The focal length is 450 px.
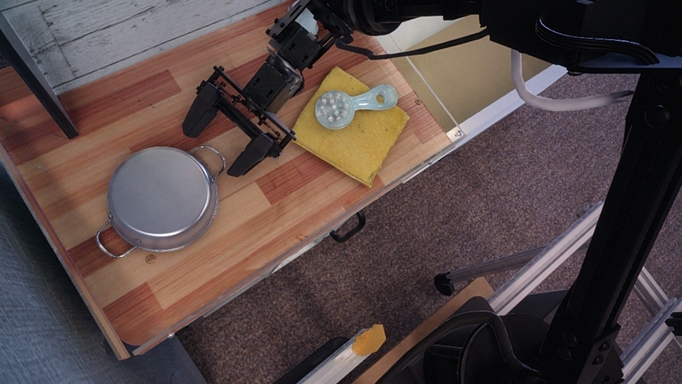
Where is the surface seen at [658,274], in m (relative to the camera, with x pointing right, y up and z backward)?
(0.834, -0.216, -1.189)

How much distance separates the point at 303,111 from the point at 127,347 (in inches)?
13.09

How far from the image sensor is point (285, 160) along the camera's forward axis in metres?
0.46

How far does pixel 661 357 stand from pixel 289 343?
923mm

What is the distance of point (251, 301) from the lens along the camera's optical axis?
91.7cm

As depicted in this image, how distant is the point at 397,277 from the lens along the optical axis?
39.71 inches

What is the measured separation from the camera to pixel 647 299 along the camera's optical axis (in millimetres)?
565

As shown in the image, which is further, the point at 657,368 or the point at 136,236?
the point at 657,368

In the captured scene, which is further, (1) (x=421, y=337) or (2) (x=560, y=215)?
(2) (x=560, y=215)

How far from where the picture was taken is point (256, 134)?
42.0 cm

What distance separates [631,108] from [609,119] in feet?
4.33

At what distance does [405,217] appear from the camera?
41.60 inches

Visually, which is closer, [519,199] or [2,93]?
[2,93]

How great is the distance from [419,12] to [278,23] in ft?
0.57

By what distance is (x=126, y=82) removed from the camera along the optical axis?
17.58 inches

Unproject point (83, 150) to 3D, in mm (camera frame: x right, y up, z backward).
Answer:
(-237, 38, -417)

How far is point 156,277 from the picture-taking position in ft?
1.31

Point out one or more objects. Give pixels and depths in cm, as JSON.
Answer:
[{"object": "silver metal pot", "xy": [145, 189], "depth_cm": 39.0}, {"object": "light blue brush", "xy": [336, 107], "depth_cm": 45.6}]
